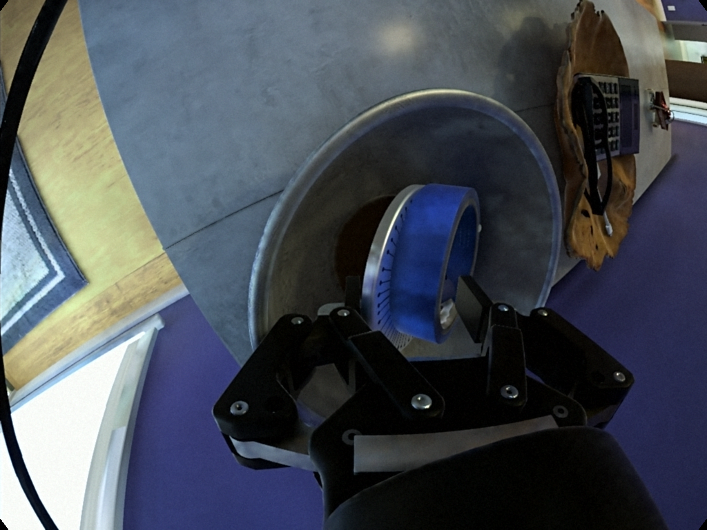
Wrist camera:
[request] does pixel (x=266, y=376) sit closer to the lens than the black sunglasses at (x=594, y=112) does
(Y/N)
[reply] Y
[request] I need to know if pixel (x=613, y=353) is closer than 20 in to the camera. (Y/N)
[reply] Y
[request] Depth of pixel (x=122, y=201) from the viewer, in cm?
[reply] Roughly 69.8 cm from the viewpoint.
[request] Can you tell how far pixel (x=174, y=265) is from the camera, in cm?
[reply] Depth: 15.5 cm.
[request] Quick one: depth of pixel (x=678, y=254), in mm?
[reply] About 275 mm from the camera.
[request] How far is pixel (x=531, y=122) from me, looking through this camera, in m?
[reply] 0.223 m, roughly.
